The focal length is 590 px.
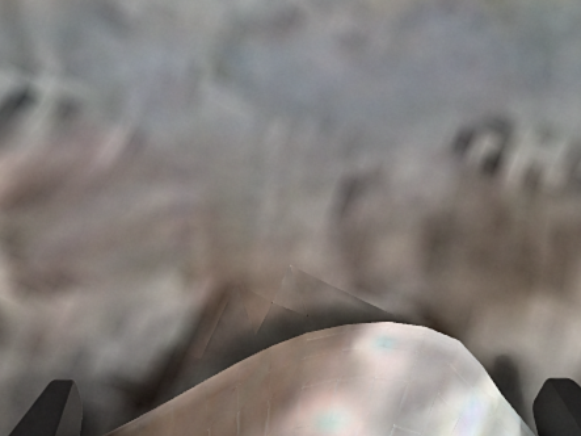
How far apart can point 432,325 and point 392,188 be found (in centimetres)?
3.7

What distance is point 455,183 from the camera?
148 mm

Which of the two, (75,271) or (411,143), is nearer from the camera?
(75,271)

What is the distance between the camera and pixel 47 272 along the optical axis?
0.387 feet

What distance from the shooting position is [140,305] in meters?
0.124

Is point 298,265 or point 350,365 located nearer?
point 350,365

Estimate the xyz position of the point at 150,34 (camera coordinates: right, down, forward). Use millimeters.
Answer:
(-33, -42, 134)

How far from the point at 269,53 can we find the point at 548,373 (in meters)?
0.092

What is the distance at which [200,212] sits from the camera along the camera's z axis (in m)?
0.138

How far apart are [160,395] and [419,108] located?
0.091 metres

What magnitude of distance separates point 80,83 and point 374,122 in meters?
0.072

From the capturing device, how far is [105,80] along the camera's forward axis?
13.9 centimetres

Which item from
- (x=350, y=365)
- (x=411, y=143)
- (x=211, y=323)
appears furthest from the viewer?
(x=411, y=143)

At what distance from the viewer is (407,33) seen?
0.140 metres

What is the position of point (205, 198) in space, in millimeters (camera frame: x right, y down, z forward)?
(-20, -5, 139)

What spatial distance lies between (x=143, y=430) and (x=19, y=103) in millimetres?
82

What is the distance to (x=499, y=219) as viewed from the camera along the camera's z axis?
0.144 metres

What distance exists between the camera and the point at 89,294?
0.120 metres

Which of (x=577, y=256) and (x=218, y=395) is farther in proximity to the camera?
(x=577, y=256)

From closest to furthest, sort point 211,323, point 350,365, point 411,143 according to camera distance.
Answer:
point 350,365 < point 211,323 < point 411,143

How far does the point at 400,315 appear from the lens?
12.6 cm

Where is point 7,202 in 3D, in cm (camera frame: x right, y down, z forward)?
(-6.0, -0.3, 12.1)

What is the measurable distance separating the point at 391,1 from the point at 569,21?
0.042m
